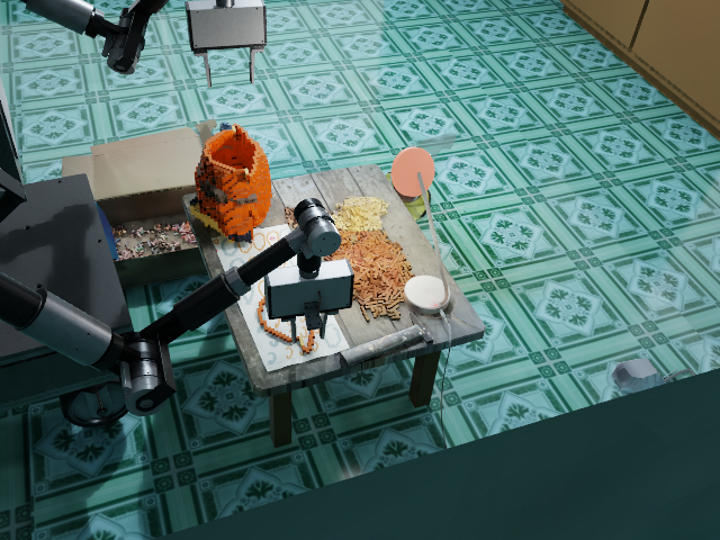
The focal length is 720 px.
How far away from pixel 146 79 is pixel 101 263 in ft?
4.795

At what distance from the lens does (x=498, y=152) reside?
2490 mm

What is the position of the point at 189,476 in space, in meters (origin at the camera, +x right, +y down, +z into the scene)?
(-0.359, 0.435, 1.512)

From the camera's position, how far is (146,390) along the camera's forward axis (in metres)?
1.064

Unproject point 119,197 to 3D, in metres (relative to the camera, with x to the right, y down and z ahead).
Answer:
(-0.675, -0.204, 2.015)

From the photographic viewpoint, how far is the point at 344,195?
1.752 metres

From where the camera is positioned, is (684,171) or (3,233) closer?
(3,233)

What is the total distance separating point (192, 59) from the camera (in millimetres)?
2824

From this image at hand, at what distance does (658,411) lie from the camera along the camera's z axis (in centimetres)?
79.4

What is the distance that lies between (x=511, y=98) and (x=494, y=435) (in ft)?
7.522

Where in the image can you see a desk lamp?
(404, 173)

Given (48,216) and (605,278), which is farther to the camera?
(605,278)

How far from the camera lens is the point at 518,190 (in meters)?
2.335

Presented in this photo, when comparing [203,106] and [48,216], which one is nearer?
[48,216]

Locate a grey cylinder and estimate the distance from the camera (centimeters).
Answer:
(366, 348), 137.4 centimeters

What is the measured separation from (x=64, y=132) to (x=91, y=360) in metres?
1.584

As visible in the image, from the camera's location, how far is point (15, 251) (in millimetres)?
1430

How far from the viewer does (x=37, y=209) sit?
5.017 ft

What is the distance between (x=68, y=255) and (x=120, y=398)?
13.04 inches
